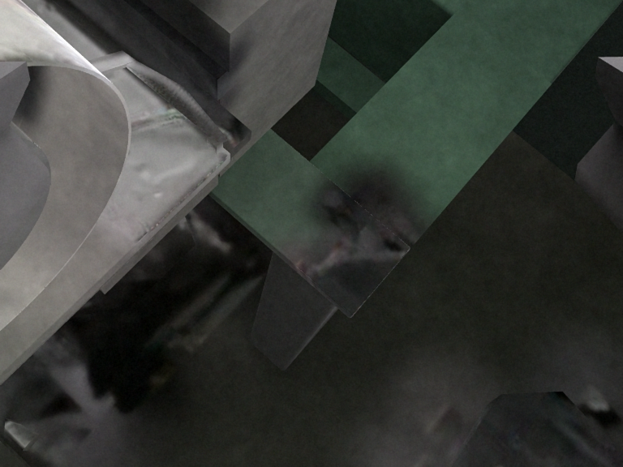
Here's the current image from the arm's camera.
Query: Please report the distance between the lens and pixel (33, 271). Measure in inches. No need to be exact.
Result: 15 in or so.
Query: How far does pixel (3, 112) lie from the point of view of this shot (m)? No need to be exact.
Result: Approximately 0.09 m.
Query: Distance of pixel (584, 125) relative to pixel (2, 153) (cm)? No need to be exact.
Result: Close to 156 cm.
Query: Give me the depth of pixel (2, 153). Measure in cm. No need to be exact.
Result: That's 10 cm.
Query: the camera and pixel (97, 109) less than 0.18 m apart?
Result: no
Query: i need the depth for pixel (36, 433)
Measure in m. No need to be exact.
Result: It's about 1.31 m away.
